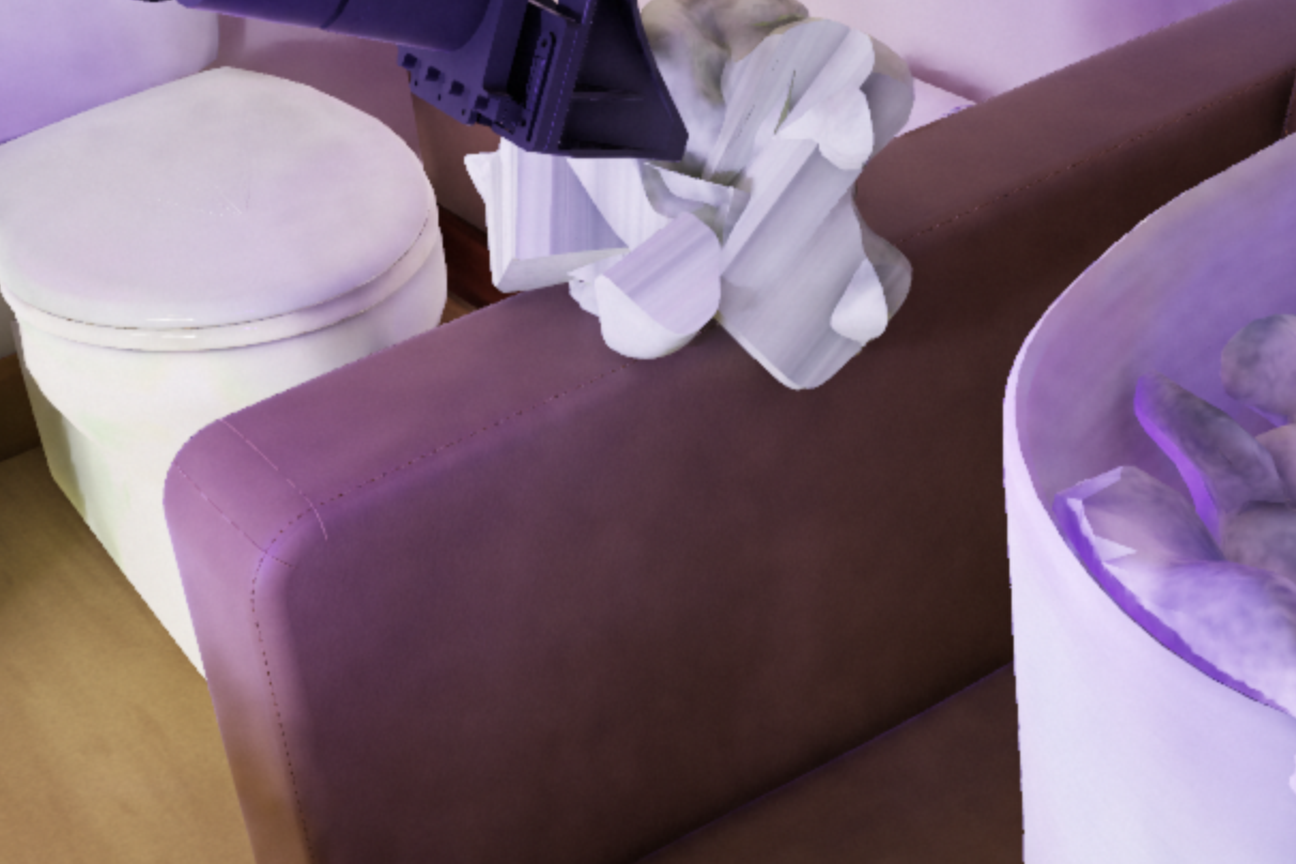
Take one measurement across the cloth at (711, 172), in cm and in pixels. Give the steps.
Real size ~ 16.8 cm
Edge pixels: (621, 354), (797, 2)
Apparent size = sqrt((797 - 621)**2 + (354 - 2)**2) = 394 px
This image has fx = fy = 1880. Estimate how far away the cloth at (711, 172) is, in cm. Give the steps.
Distance from the camera = focal length * real size / apparent size = 1880 * 16.8 / 394 = 80.2 cm
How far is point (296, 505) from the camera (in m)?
0.706
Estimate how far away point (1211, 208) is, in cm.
59.1
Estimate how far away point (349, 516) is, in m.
0.708
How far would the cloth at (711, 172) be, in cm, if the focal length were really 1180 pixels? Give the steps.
Distance from the camera = focal length * real size / apparent size = 1180 * 16.8 / 394 = 50.3 cm
